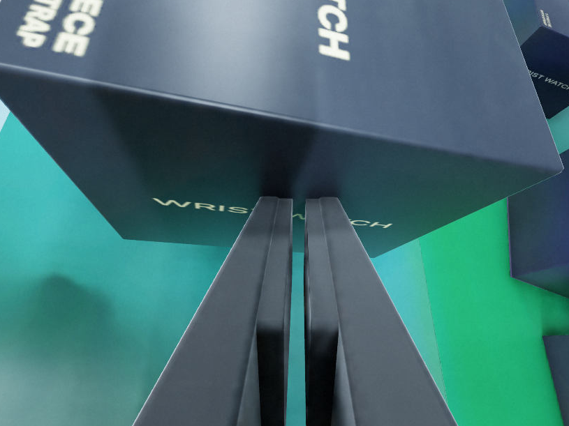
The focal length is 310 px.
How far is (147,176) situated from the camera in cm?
6.1

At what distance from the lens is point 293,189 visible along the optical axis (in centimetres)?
6.5

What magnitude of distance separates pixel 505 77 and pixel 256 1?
51 millimetres

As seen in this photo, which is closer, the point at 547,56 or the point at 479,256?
the point at 479,256

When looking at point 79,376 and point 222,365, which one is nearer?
point 222,365

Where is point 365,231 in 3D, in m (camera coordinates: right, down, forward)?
(0.024, 0.006, 0.090)

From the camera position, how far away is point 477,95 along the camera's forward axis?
0.06 meters

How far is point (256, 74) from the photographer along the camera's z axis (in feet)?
0.15

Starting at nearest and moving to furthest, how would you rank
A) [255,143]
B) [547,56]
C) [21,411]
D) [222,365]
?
1. [222,365]
2. [255,143]
3. [21,411]
4. [547,56]

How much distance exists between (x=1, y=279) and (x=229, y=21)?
0.621 ft

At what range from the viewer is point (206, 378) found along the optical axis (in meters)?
0.03

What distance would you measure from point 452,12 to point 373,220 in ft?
0.16

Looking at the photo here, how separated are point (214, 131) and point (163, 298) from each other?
152 millimetres

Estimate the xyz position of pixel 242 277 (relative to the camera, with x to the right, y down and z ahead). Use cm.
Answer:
(-0.5, 0.8, 4.0)

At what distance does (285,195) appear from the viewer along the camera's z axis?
0.07 meters

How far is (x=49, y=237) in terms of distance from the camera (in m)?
0.18

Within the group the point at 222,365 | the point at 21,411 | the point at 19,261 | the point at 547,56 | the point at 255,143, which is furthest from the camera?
the point at 547,56

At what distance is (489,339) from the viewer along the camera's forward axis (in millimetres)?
203

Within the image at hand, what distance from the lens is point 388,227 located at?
86 millimetres

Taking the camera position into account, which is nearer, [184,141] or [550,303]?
[184,141]

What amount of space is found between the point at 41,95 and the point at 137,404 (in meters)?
0.16

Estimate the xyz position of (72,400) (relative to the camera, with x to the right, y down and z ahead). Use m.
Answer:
(-0.100, 0.089, 0.150)

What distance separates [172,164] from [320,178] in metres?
0.03
